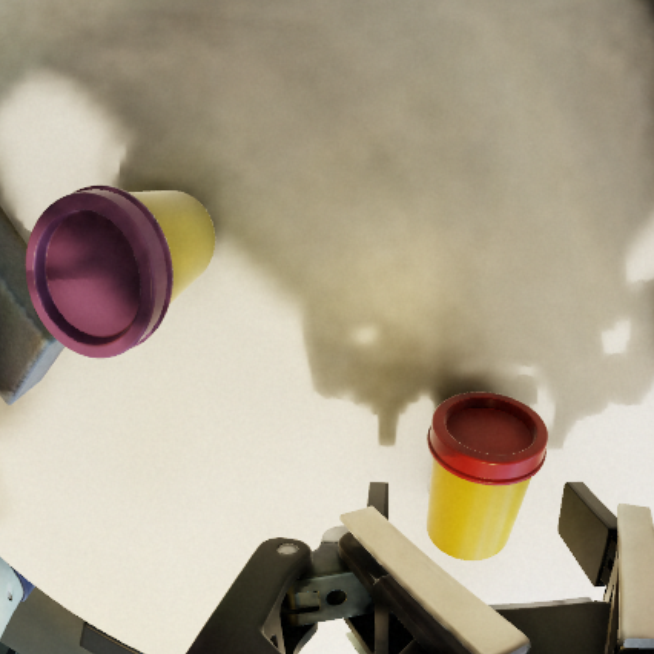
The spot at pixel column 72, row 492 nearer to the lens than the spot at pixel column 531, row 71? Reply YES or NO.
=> NO.
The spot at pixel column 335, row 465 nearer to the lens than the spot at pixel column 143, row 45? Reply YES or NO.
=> NO.
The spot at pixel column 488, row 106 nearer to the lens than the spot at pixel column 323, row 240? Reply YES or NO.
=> YES.
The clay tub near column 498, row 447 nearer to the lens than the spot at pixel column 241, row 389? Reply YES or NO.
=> YES.
